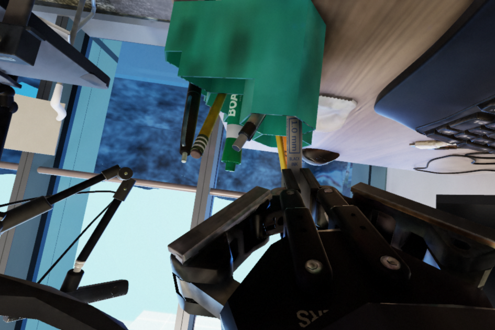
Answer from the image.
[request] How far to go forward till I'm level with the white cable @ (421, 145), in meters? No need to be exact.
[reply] 0.24 m
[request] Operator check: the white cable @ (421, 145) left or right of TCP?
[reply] right
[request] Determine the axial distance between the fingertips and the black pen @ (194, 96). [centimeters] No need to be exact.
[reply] 3 cm
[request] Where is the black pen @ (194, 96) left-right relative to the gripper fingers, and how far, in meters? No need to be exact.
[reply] left: 0.08 m
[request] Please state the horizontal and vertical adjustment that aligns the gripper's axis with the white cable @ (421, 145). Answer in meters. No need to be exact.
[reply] right: 0.29 m; down: 0.05 m
